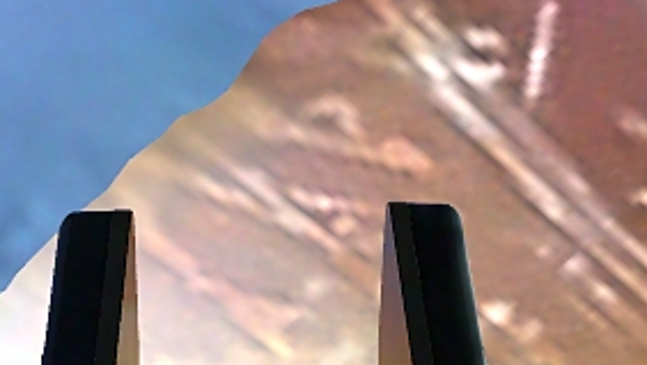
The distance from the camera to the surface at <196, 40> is 39.7 centimeters.
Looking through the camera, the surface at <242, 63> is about 40.6 centimeters away.
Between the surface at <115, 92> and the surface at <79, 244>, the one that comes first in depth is the surface at <79, 244>.
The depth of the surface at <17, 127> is 39.8 centimeters.
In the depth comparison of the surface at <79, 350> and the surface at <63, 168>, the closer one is the surface at <79, 350>.
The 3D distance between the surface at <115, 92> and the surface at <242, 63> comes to 3.2 centimeters.
